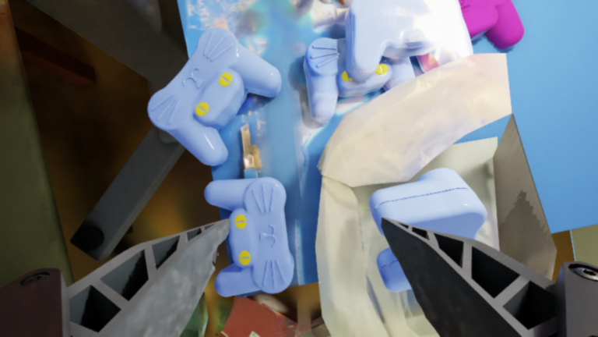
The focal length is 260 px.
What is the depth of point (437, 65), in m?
0.28
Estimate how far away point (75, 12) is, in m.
0.27
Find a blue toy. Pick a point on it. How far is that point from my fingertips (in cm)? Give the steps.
Where the fingertips would meet: pixel (305, 222), depth ≈ 11.6 cm
Blue toy: pixel (267, 230), depth ≈ 26.4 cm
Forward = object depth - fingertip depth = 26.4 - 11.6 = 14.8 cm
Right of the fingertips ≈ -3.5 cm
Down from the fingertips ≈ 3.9 cm
Distance = √(forward² + right² + down²) = √(14.8² + (-3.5)² + 3.9²) = 15.7 cm
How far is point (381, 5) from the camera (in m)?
0.26
